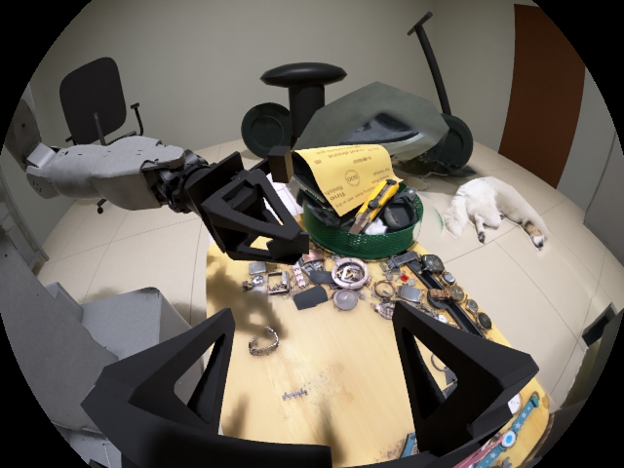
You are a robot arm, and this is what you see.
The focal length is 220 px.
* **camera depth of the yellow utility knife at (380,195):** 42.8cm
* **measured distance the long black bar at (453,312) to the yellow utility knife at (380,195):** 26.2cm
* **the long black bar at (453,312) or the green basket at (316,227) farther away:** the green basket
* **measured depth of point (392,255):** 40.0cm
* **the green basket at (316,227) ↔ point (411,443) distance:** 38.7cm
